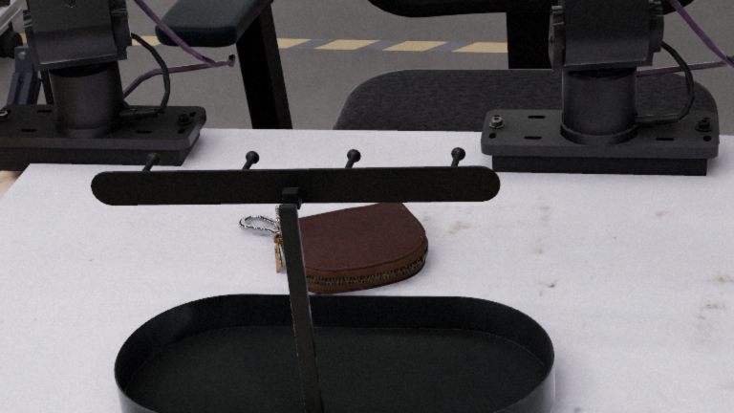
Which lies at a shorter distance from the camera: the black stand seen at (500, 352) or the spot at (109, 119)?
black stand seen at (500, 352)
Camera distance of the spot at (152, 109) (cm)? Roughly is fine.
132
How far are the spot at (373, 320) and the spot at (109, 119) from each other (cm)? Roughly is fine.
39
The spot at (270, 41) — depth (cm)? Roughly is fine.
163
